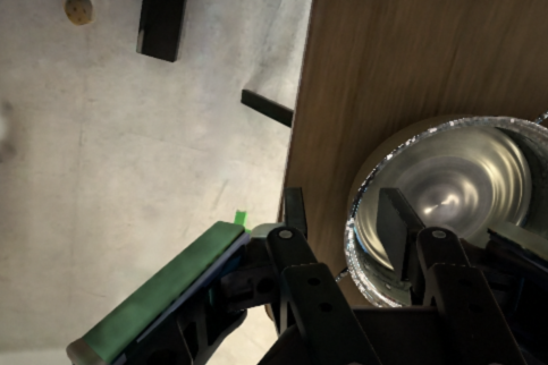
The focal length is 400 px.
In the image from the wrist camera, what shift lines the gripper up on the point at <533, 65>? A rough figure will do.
0.08 m right / 0.06 m up
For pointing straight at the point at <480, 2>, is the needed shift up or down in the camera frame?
up
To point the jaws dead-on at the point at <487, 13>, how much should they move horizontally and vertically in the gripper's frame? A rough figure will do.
0.06 m right / 0.08 m up
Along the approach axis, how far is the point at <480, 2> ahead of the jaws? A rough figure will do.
roughly 0.02 m
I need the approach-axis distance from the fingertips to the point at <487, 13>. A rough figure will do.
roughly 0.02 m
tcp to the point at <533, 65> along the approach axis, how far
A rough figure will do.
roughly 0.02 m
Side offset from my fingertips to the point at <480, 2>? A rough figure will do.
0.05 m right
